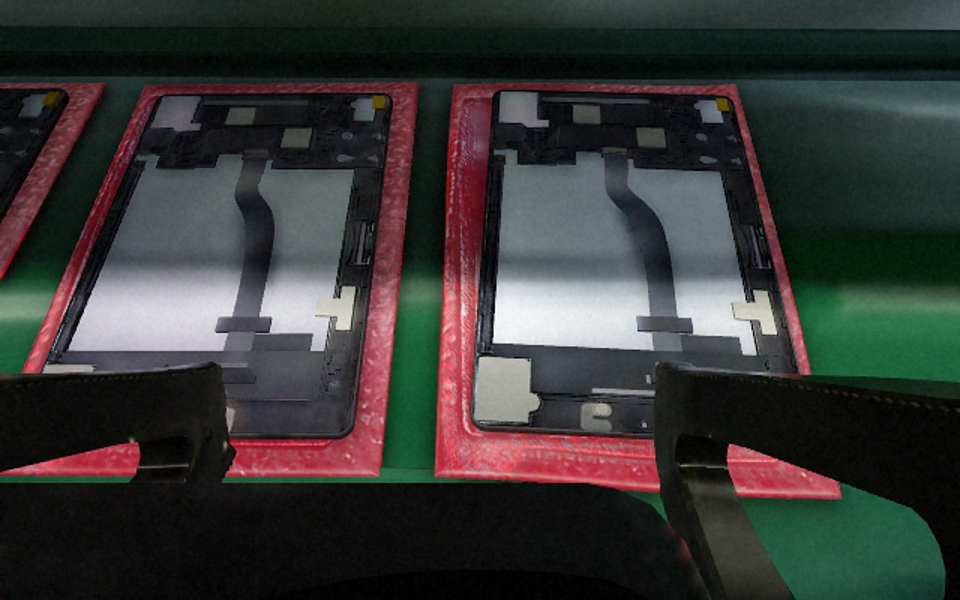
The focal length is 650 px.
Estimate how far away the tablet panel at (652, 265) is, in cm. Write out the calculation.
Real span ≈ 16.5 cm
Edge pixels: (480, 261), (775, 269)
Span in pixels = √((775 − 480)² + (269 − 261)²) = 295 px
Distance = focal length × real span / span in pixels = 650 × 16.5 / 295 = 36.4 cm
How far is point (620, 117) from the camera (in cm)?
43.2
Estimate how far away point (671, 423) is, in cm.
8.9
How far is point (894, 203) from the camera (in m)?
0.40
